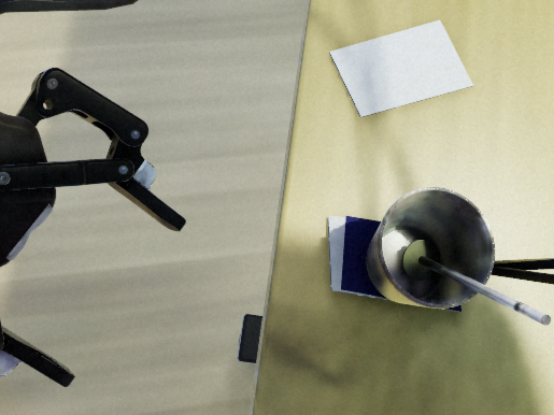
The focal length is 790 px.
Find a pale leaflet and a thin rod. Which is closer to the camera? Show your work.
Pale leaflet: pixel (399, 72), depth: about 54.5 cm
Thin rod: pixel (418, 260), depth: about 49.3 cm
Comparison: 49.3 < 54.5
Answer: thin rod
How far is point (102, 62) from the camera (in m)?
1.394
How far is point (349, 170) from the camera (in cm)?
52.0
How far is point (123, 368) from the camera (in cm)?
124.7
